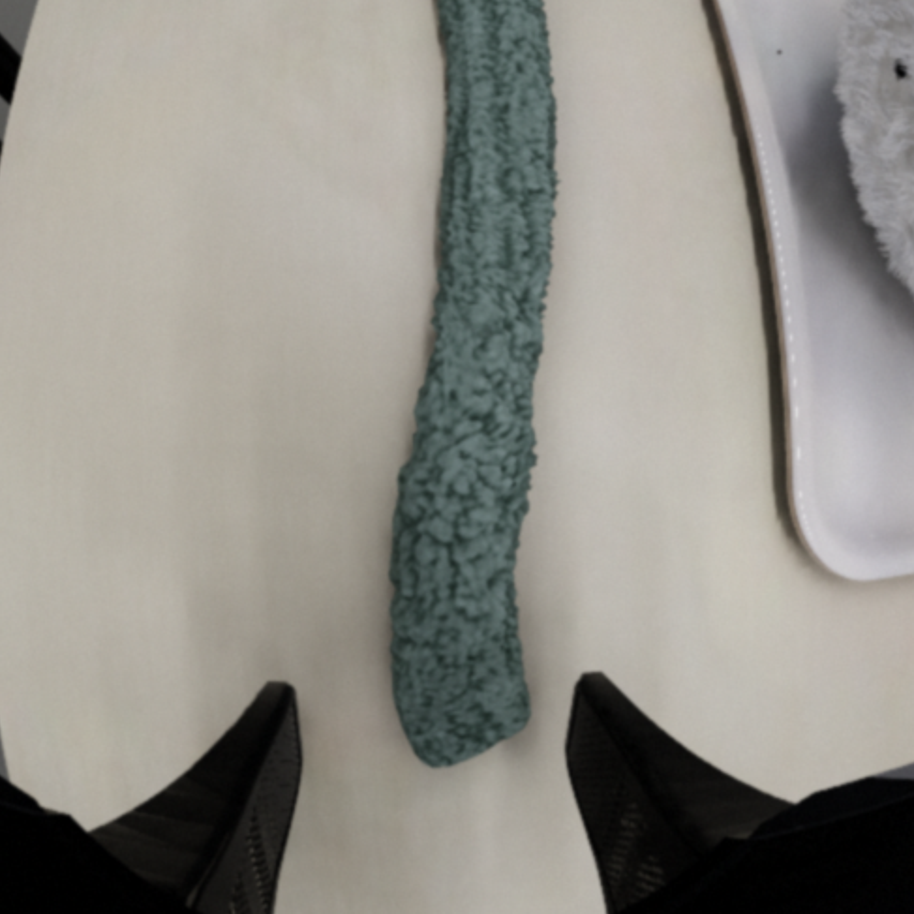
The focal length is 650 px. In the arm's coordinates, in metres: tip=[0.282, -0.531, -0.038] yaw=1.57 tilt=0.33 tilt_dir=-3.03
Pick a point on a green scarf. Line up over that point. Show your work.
Green scarf: pixel (440, 584)
Where the gripper would land: (434, 678)
Gap right in the picture ~ 0.001 m
Gap up in the picture ~ 0.025 m
Picture right, in the arm's axes = (cos(yaw), sin(yaw)) = (cos(1.57), sin(1.57)) = (0.001, 1.000)
Picture up, in the arm's axes = (-sin(yaw), cos(yaw)) = (-1.000, 0.001)
Move = gap right * picture right + gap up * picture up = 0.001 * (0.001, 1.000) + 0.025 * (-1.000, 0.001) = (-0.025, 0.001) m
New position = tip + move = (0.282, -0.531) + (-0.025, 0.001) = (0.257, -0.530) m
Length of the move = sqrt((-0.025)**2 + 0.001**2) = 0.025 m
Lined up before the move (within 0.02 m)? 0.025 >= 0.02, so no
